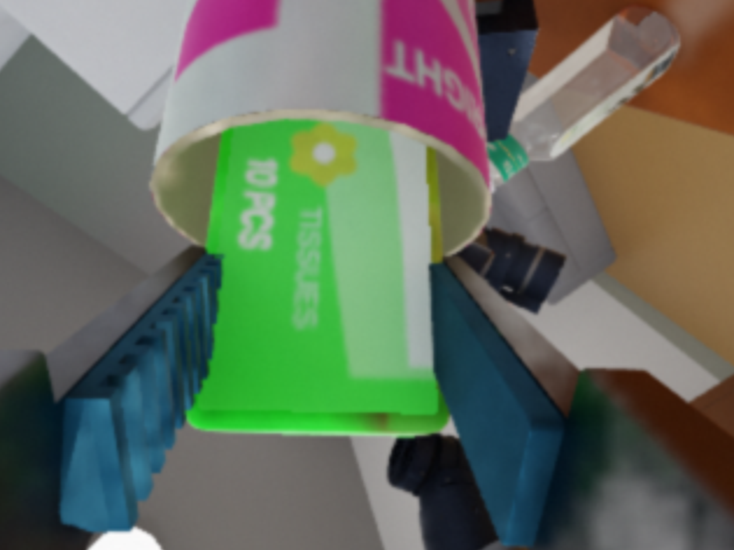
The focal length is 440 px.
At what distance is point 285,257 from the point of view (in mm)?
80

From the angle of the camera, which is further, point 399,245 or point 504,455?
point 399,245

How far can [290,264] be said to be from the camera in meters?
0.080

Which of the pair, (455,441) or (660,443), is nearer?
(660,443)

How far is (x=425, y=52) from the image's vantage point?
72 millimetres

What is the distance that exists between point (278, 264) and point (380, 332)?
0.88 inches

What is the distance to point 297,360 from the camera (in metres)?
0.074

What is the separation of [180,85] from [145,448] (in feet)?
0.194

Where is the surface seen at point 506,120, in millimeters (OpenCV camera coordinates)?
(78, -89, 259)

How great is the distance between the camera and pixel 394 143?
0.092 metres

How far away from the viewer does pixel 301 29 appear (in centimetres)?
6.7

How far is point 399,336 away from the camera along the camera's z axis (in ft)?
0.254

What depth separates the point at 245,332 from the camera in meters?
0.075

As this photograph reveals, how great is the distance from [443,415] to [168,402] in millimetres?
43

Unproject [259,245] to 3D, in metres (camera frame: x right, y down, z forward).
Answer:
(-0.020, -0.005, 0.081)

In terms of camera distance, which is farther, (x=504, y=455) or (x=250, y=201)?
(x=250, y=201)
